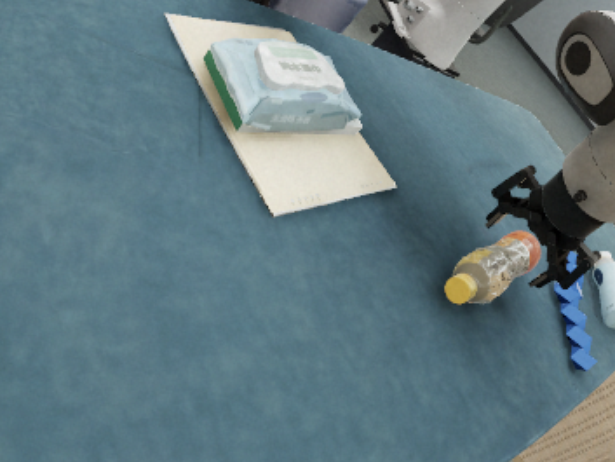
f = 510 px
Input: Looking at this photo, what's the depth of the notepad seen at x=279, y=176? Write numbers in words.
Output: Fifty-one centimetres
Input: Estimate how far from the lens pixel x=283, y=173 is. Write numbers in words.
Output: Fifty-two centimetres
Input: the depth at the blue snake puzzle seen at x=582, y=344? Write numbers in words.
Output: Sixty-one centimetres
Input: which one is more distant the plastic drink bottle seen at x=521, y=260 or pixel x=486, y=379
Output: The plastic drink bottle seen at x=521, y=260
